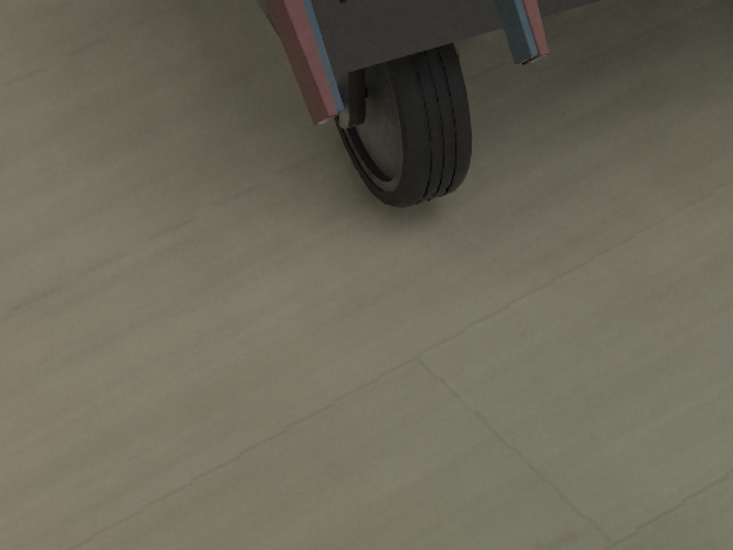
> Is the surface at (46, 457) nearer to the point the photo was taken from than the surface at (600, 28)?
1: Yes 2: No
1
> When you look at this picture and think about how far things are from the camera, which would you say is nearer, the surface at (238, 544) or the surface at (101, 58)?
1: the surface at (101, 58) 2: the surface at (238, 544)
2
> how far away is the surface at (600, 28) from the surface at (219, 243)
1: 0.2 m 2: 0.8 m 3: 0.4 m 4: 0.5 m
3
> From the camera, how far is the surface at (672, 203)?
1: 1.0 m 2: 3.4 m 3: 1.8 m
3
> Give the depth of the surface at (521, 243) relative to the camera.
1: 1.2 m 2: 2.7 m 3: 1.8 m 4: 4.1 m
3
